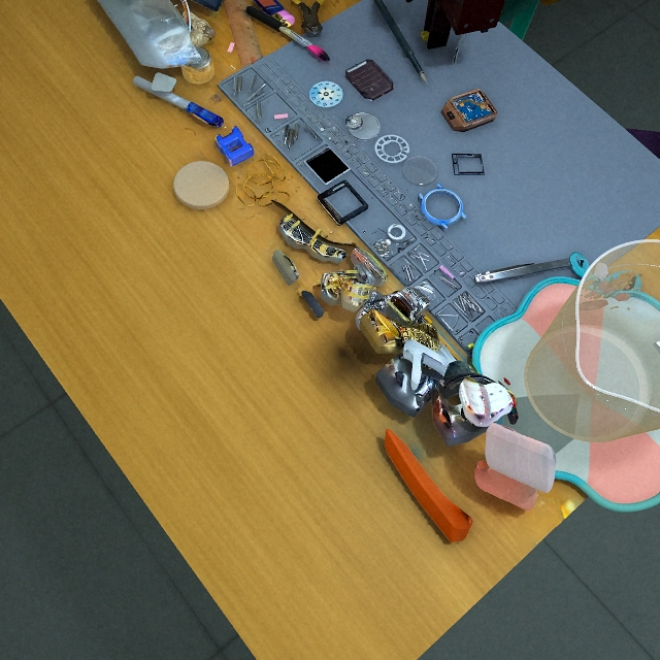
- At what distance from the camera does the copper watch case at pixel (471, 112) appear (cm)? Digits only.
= 73.7
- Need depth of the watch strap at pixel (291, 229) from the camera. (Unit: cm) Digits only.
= 66.6
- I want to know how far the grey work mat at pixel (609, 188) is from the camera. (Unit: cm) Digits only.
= 71.4
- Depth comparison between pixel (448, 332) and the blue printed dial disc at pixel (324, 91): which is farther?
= blue printed dial disc at pixel (324, 91)
